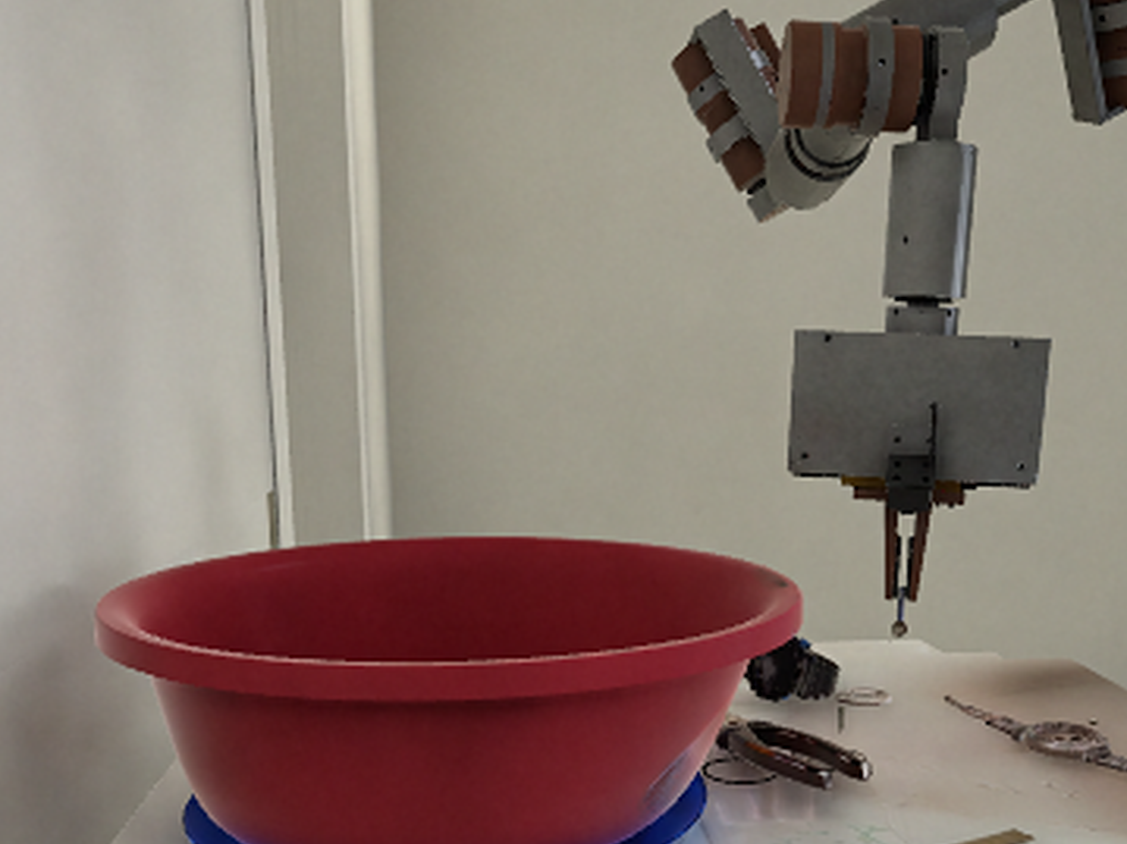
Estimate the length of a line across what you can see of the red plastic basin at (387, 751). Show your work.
Real size ~ 26.2 cm
Opposite edges: (160, 709), (728, 709)
Size in the image = 728 - 160 = 568 px
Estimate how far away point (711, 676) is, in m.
0.601
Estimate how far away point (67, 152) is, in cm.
73.3
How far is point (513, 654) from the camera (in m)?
0.836
